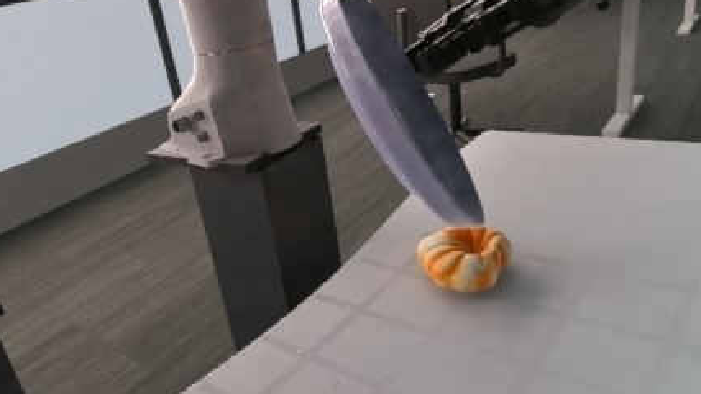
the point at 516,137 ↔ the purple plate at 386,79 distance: 644 millimetres
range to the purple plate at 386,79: 467 millimetres
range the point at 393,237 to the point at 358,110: 450 millimetres
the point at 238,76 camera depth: 726 millimetres
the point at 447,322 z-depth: 591 millimetres
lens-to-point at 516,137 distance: 1056 millimetres
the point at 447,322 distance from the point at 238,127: 360 millimetres
